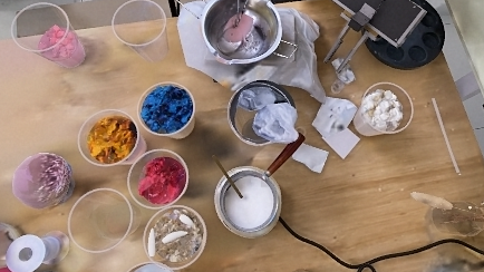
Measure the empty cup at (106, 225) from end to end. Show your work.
Real size ≈ 9.5 cm
Edges: (79, 198), (122, 241)
Size in the image = sqrt((122 - 79)^2 + (241 - 198)^2) = 61 px
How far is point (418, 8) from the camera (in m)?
0.66
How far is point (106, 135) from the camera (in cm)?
62.9
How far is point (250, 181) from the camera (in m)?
0.63
